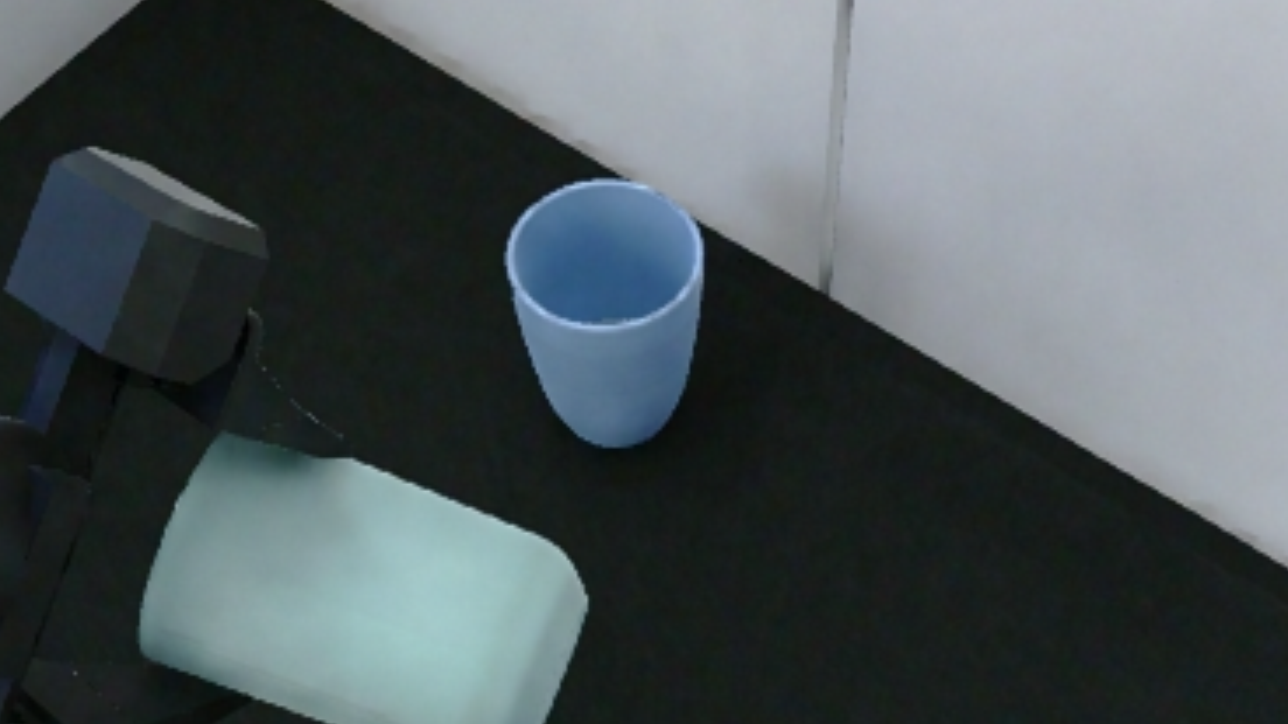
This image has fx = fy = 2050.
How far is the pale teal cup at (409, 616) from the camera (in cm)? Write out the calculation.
True size ≈ 10.8 cm
Edge pixels: (165, 528), (563, 672)
Apparent size = √((563 − 165)² + (672 − 528)²) = 423 px
Distance from the camera = focal length × true size ÷ apparent size = 2050 × 10.8 ÷ 423 = 52.3 cm
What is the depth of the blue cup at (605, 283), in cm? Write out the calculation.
True size ≈ 11.6 cm
Edge pixels: (605, 181), (605, 446)
Apparent size = 446 − 181 = 265 px
Distance from the camera = focal length × true size ÷ apparent size = 2050 × 11.6 ÷ 265 = 89.7 cm
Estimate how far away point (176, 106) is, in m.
1.005
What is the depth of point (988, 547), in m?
0.875
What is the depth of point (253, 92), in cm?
101.0
